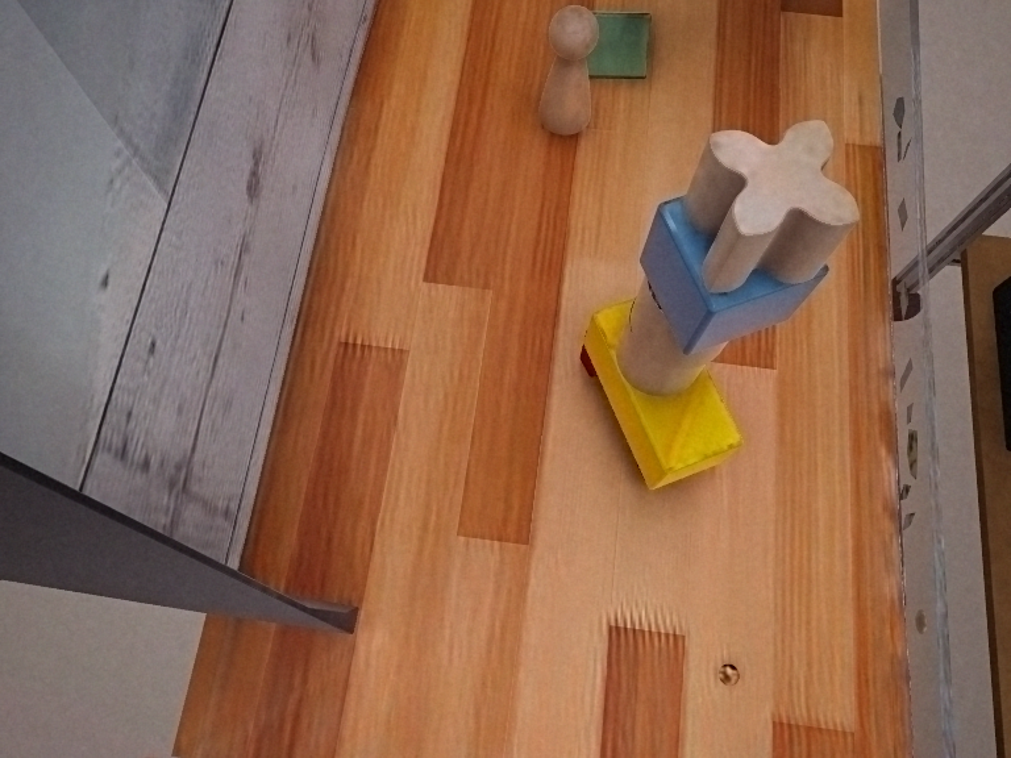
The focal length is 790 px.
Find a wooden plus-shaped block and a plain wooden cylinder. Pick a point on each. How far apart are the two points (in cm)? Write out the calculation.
Wooden plus-shaped block: at (802, 212), depth: about 15.3 cm
Plain wooden cylinder: at (656, 380), depth: about 24.7 cm
Offset across the image: about 3.5 cm
Depth offset = 24.7 - 15.3 = 9.4 cm
Distance = sqrt(offset across the image^2 + depth offset^2) = sqrt(3.5^2 + 9.4^2) = 10.0 cm
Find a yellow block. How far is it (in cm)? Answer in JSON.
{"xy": [681, 434], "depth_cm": 25.6}
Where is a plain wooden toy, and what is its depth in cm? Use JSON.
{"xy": [565, 117], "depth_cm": 35.5}
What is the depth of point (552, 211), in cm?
35.2
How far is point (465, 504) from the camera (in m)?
0.307
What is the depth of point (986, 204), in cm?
69.4
